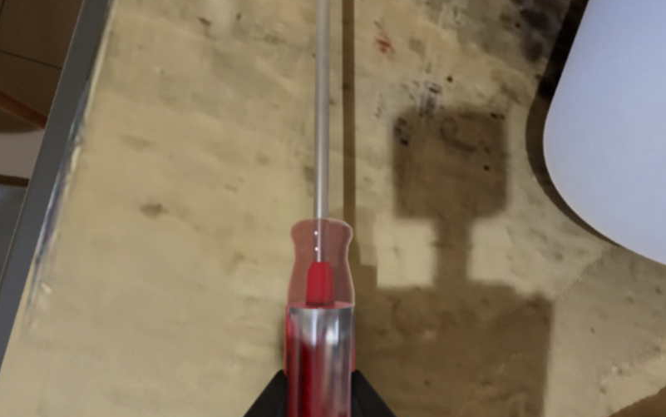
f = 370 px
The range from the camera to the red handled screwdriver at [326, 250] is 0.099 m.
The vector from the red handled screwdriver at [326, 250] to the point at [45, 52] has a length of 0.993 m.
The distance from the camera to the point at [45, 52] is 0.798 m.
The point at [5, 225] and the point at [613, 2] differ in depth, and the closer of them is the point at [613, 2].
